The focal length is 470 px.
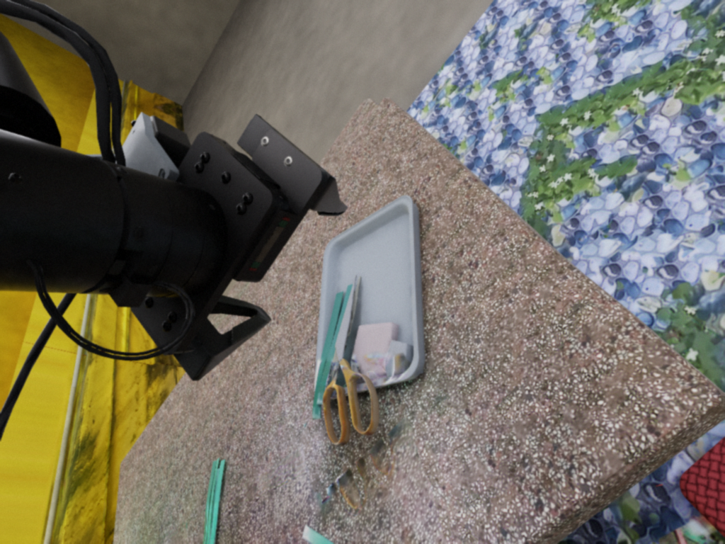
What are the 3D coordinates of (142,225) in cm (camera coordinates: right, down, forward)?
(-8.8, -1.9, 19.0)

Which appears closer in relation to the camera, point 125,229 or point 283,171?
point 125,229

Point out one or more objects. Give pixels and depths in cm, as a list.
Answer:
- gold handled scissors (346, 426): 62.6 cm

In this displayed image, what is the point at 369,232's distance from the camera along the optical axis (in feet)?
2.529

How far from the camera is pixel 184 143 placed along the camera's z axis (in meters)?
0.282

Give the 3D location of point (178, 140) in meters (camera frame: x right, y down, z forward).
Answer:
(-0.108, -0.078, 0.280)

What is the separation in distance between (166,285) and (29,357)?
15.5 cm

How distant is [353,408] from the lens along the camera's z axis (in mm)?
617

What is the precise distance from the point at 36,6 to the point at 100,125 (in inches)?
2.05

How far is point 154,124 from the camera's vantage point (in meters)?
0.279

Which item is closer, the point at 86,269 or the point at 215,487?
the point at 86,269

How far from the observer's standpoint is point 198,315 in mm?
238

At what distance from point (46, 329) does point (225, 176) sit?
169 mm

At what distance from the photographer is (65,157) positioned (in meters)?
0.172

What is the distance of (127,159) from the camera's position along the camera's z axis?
26.6 cm

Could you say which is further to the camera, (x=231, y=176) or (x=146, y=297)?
(x=146, y=297)

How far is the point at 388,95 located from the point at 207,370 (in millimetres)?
1842

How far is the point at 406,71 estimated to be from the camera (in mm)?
1890
